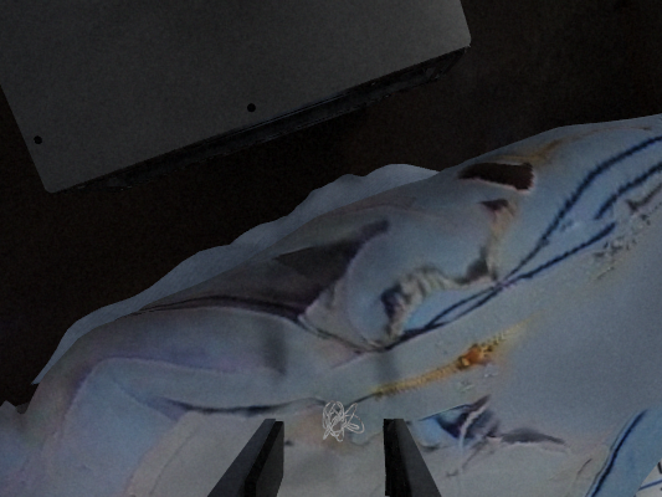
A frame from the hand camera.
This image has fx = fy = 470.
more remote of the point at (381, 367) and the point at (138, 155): The point at (138, 155).
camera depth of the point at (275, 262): 7.7 inches.
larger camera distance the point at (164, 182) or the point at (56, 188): The point at (164, 182).
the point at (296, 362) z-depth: 7.4 inches.
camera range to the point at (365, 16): 20.1 inches.
